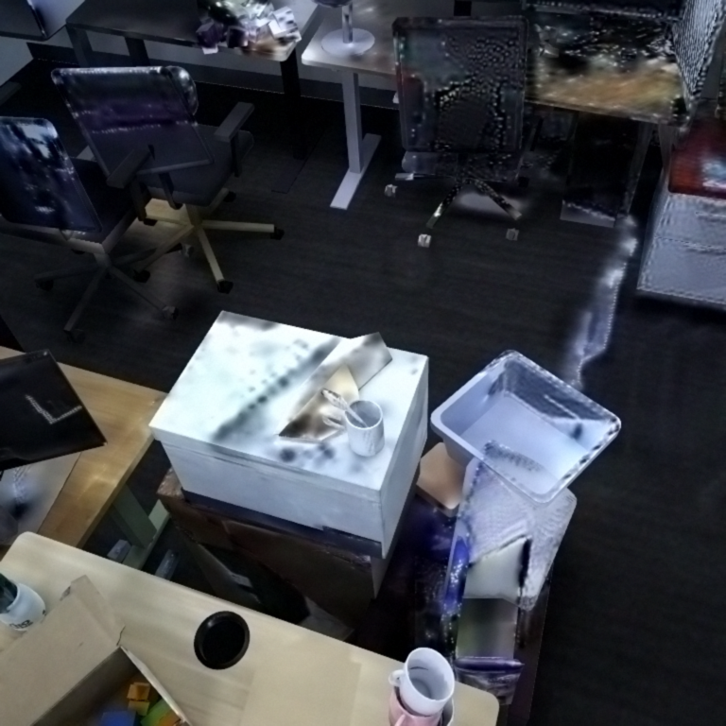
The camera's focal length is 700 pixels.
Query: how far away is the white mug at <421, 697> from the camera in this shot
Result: about 2.8 feet
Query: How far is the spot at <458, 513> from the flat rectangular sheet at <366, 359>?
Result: about 1.6 feet
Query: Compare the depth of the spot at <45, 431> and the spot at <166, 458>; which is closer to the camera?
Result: the spot at <45, 431>
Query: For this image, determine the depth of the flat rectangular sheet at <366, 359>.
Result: about 4.8 feet
